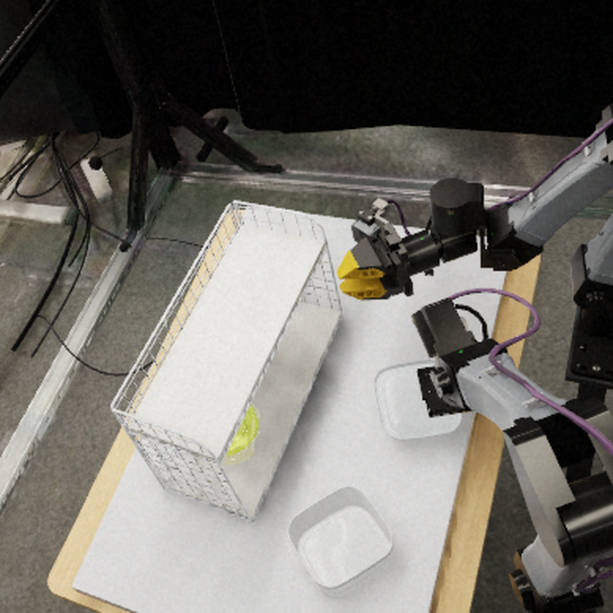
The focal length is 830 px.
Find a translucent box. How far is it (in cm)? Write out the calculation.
Pixel: (345, 520)
Endpoints: (304, 566), (382, 516)
Size in the image = √((382 − 304)² + (566 − 516)²) = 93 px
Actual size ≈ 13.4 cm
Distance = focal length × actual size / size in the image = 830 × 13.4 / 93 = 119.6 cm
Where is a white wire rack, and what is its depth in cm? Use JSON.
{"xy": [257, 333], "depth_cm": 119.4}
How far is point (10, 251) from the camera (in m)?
2.718
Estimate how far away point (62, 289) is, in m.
2.539
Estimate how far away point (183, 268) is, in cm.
245.8
